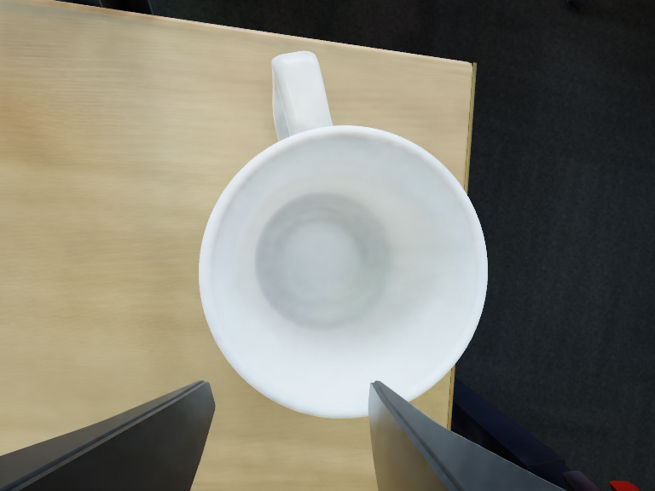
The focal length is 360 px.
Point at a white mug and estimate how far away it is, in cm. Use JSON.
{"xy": [330, 262], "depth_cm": 20.0}
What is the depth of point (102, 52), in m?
0.19
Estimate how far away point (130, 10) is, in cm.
20.7
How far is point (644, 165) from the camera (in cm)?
107.2
